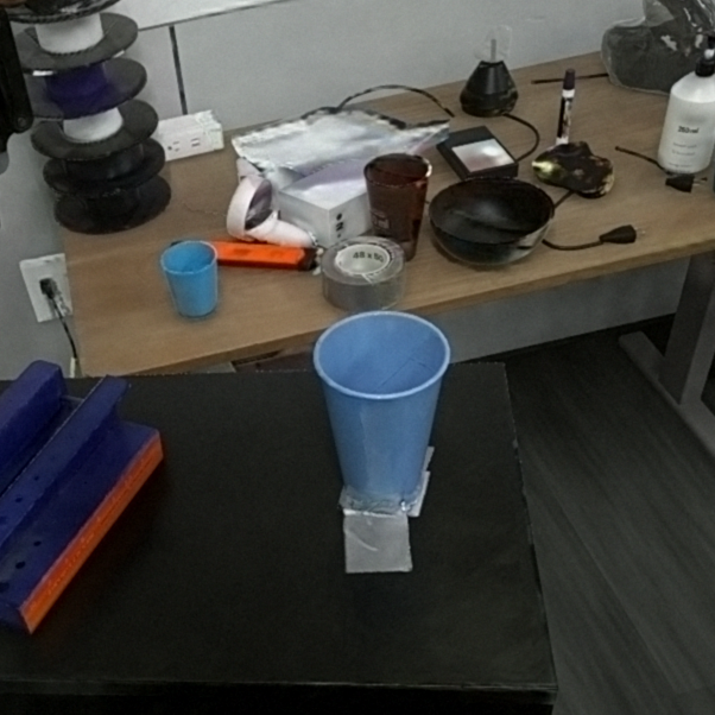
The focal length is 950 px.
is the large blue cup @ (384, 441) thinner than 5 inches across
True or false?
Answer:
True
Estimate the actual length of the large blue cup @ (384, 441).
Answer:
5.1 inches, roughly.
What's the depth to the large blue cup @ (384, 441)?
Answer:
Roughly 25.4 inches.
